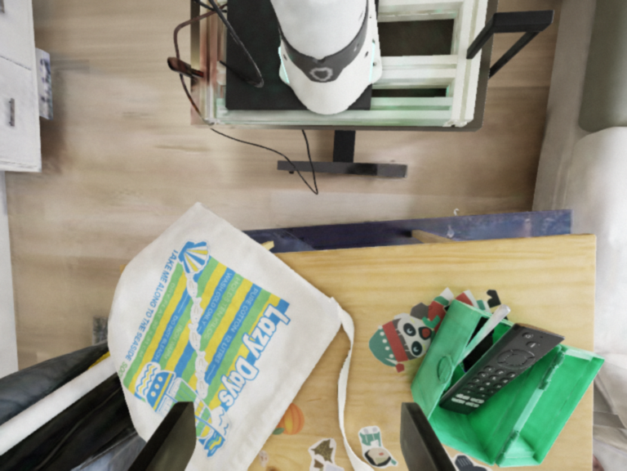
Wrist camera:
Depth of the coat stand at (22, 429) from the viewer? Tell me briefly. 381 millimeters or so.
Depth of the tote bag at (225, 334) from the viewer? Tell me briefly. 321 millimeters or so.
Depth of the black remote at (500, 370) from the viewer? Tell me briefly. 228 millimeters or so.
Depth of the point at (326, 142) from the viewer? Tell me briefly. 1211 millimeters or so.
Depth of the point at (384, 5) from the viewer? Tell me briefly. 419 millimeters or so.
